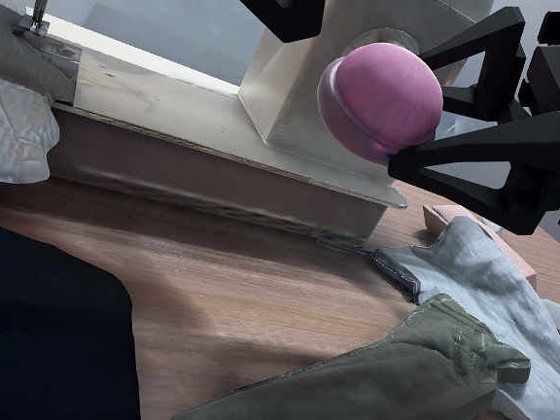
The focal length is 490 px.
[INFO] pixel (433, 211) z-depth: 52.0 cm
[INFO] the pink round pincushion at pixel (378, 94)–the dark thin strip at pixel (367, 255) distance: 22.8 cm
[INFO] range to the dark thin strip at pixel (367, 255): 43.0 cm
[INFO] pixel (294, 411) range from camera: 22.7 cm
